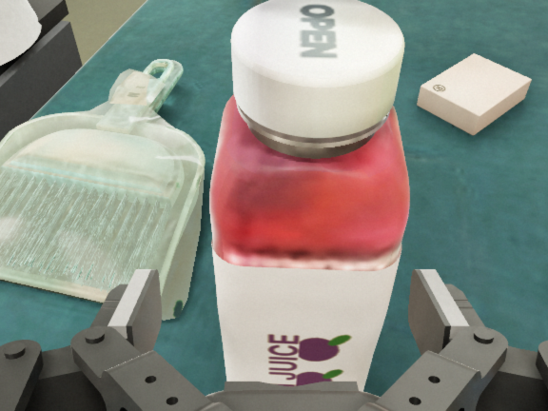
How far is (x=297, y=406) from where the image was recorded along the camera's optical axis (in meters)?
0.122

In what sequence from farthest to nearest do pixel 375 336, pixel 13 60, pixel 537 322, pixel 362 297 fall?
pixel 13 60 → pixel 537 322 → pixel 375 336 → pixel 362 297

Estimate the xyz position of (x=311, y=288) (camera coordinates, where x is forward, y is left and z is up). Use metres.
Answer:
(0.165, -0.011, -0.025)

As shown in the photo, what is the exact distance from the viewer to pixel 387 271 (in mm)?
161

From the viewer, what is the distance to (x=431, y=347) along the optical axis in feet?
0.540

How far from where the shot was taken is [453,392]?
11.7cm

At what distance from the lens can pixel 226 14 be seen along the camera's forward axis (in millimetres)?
551

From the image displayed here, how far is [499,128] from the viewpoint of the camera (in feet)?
1.382

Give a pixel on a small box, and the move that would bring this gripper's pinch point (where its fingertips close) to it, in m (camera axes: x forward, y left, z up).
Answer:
[493,89], offset (0.228, -0.163, 0.116)

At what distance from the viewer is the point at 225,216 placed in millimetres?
149

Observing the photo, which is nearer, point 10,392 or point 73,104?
point 10,392

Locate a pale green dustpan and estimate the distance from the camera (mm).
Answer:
[119, 167], 343 mm

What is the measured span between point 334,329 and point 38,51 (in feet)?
1.449

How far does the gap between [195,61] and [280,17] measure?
365 mm

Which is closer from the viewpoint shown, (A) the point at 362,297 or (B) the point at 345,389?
(B) the point at 345,389

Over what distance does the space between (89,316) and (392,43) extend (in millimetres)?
238

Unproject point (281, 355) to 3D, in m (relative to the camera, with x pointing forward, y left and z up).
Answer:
(0.194, -0.002, -0.052)

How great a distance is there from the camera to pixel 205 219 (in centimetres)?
35.7

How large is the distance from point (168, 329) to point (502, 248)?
20.3 cm
